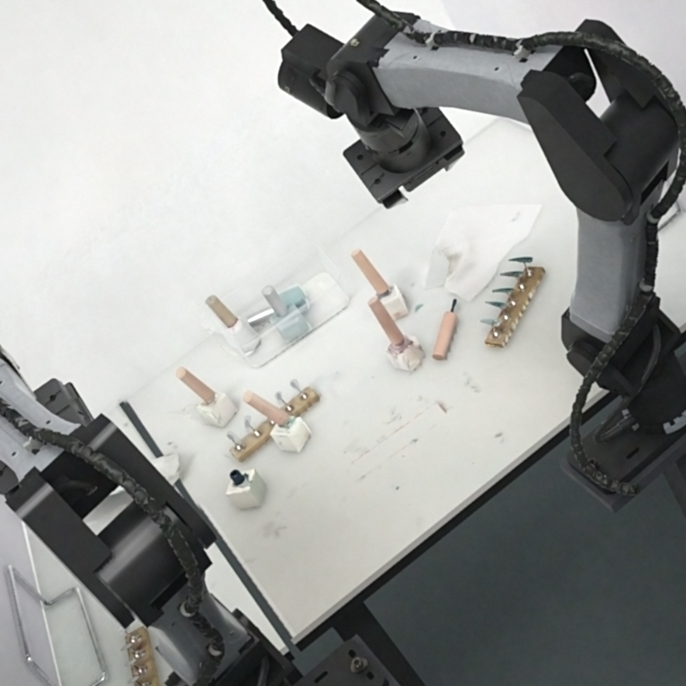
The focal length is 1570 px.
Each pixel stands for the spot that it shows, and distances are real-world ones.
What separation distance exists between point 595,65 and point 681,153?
9.8 centimetres

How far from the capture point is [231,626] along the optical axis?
128.4 centimetres

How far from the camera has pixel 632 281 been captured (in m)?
1.31

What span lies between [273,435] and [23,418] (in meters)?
0.58

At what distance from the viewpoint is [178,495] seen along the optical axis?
43.54 inches

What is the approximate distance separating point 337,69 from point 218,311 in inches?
21.90

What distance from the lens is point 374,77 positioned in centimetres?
129.1

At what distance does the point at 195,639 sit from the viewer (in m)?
1.23

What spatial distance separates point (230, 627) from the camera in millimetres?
1280

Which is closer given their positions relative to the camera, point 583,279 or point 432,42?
point 432,42

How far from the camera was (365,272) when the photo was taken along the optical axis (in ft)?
5.73

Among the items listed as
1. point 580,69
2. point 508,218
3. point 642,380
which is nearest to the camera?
point 580,69

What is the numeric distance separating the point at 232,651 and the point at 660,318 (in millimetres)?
485

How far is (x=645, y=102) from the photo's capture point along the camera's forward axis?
1.17m

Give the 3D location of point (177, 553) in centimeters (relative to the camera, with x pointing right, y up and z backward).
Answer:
(-11.3, -14.4, -107.5)

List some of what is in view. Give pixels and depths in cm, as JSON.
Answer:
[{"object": "white paper tissue", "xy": [480, 234], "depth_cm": 181.7}, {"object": "white square nail polish bottle", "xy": [240, 484], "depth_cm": 165.8}]

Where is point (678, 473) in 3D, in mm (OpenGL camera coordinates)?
(321, -124, -1494)

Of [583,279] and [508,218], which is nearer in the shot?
[583,279]
